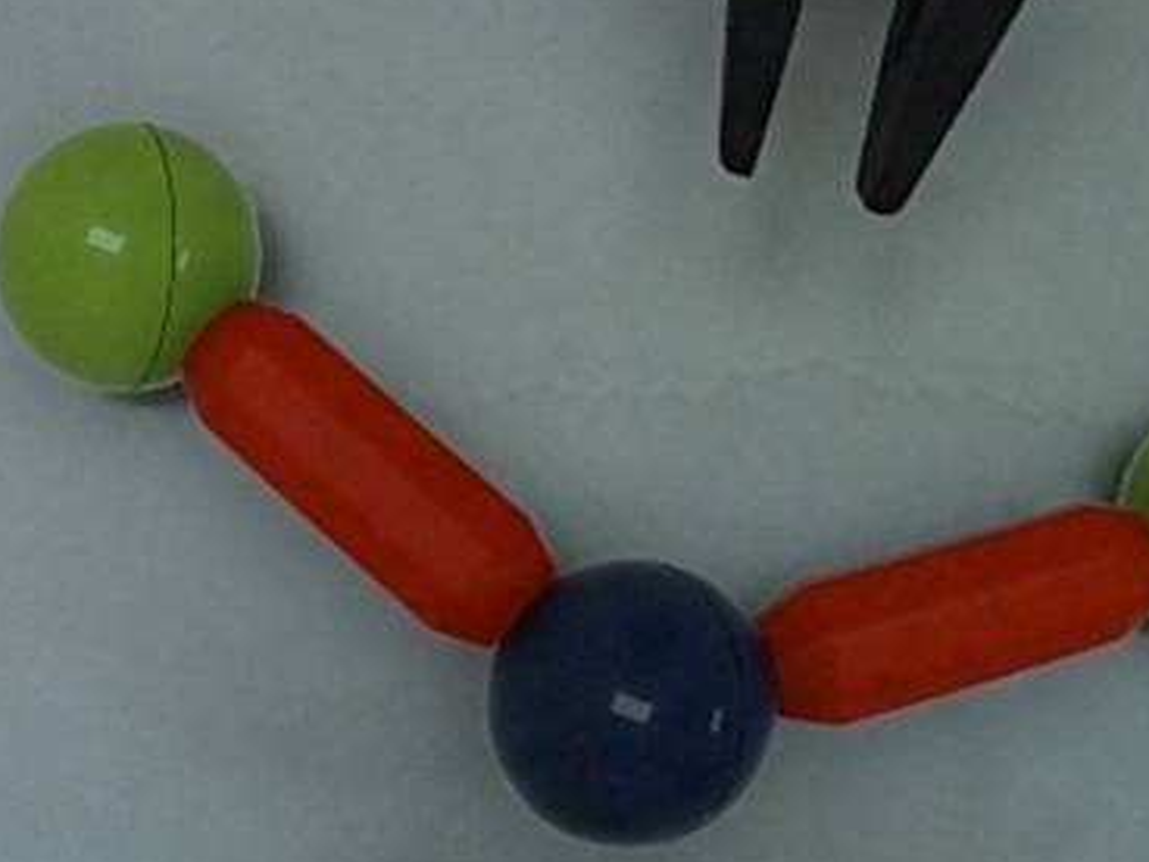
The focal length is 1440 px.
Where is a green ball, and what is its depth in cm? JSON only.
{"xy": [132, 254], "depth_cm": 16.2}
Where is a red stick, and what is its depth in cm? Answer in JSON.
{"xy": [460, 569], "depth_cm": 16.3}
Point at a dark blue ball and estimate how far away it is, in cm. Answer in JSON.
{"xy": [579, 679], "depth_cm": 15.3}
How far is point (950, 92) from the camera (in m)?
0.129
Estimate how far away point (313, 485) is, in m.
0.166
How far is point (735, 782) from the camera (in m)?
0.157
